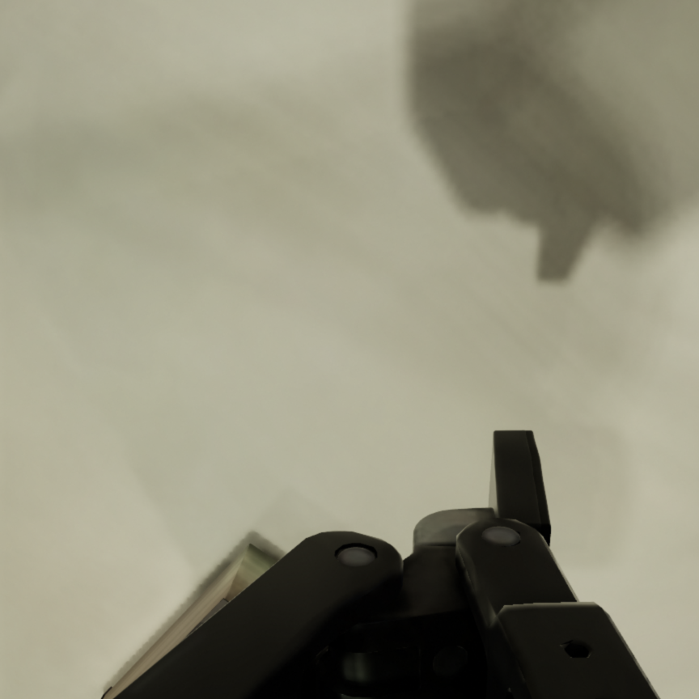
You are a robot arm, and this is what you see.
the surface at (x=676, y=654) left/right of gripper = Right.
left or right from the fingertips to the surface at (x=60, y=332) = Left.
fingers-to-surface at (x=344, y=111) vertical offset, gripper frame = 6.1 centimetres up.
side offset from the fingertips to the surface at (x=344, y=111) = 5.6 centimetres left.
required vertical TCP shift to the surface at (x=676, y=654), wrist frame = 9.5 centimetres down.
